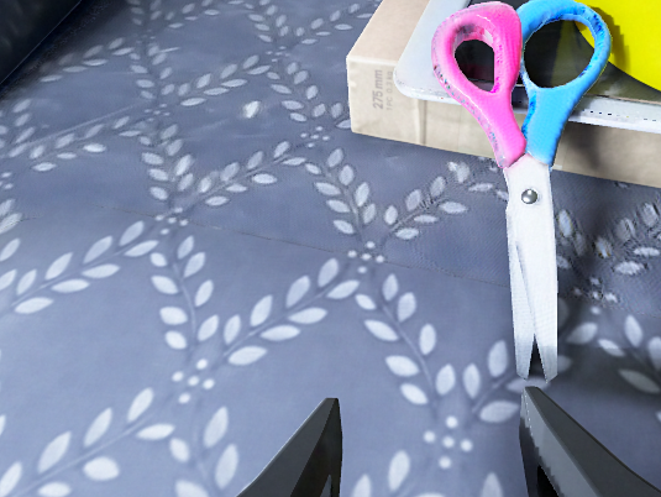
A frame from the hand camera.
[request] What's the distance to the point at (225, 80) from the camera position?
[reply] About 10.9in.
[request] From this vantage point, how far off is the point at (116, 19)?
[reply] About 12.6in.
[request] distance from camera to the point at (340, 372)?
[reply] About 6.8in.
